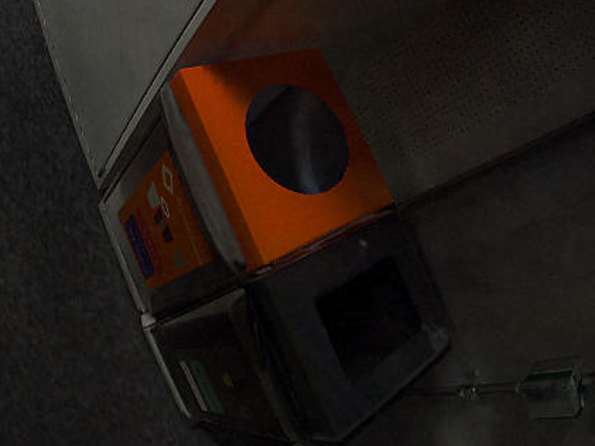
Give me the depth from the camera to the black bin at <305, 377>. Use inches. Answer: 25.5 inches
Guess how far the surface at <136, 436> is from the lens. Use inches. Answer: 43.2 inches
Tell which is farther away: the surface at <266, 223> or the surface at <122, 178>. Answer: The surface at <122, 178>
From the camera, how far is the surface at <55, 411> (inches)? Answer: 39.3 inches
